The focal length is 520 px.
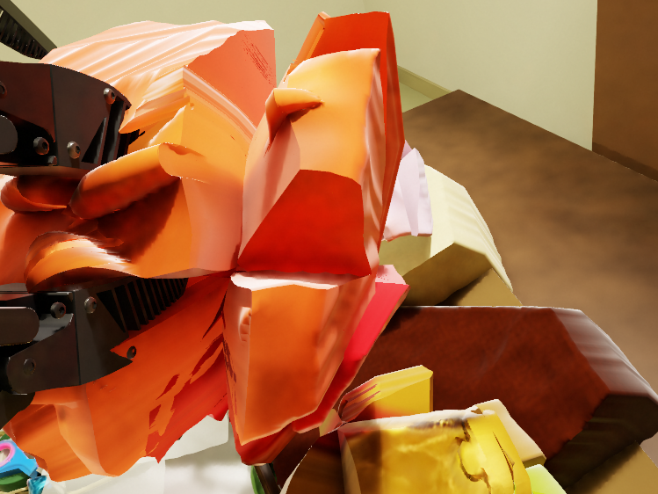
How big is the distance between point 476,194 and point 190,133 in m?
0.615

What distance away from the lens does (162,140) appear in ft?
0.474

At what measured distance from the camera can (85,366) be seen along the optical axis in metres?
0.127

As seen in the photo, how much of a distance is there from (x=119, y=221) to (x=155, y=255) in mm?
17

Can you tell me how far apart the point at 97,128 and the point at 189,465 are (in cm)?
43.4

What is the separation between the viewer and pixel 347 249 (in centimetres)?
16.9

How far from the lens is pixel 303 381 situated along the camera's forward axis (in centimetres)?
13.1

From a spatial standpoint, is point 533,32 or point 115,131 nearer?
point 115,131

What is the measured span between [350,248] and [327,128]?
0.133 feet

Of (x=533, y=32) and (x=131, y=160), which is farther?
(x=533, y=32)

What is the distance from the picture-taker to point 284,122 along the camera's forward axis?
0.500 ft

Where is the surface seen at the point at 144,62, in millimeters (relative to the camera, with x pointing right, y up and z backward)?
(-60, 60, -179)

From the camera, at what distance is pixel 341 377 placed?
15.7cm

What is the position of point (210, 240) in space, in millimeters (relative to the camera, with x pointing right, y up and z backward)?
(-32, 2, -148)

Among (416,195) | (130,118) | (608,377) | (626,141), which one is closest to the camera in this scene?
(130,118)

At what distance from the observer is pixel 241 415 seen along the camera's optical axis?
141 mm

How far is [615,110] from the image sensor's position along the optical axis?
76.8 centimetres
